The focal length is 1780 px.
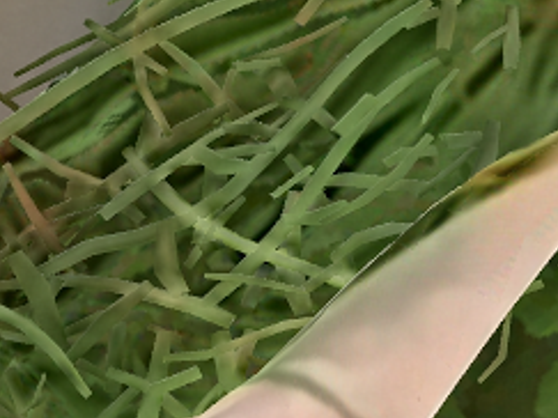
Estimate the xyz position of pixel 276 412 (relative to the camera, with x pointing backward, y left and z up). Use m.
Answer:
(-0.541, 0.001, -0.061)

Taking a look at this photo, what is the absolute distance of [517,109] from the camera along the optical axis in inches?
27.50

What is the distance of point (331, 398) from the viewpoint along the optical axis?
1.783ft

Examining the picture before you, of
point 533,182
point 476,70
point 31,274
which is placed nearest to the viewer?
point 533,182

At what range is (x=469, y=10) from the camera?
70.3cm

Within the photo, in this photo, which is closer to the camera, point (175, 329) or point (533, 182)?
point (533, 182)

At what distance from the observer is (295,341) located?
563mm

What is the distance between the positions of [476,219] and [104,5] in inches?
10.96

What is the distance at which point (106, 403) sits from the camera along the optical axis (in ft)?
2.194

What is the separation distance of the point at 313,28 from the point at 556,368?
162 millimetres

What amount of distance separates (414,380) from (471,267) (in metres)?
0.040

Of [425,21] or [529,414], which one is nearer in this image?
[529,414]

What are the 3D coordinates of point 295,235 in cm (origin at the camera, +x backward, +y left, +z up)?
(-66.2, -0.6, -1.0)

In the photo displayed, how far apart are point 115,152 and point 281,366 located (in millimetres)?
166

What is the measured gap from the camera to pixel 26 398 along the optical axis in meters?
0.662

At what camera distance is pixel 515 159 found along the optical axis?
57.4 cm

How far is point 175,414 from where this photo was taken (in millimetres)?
655
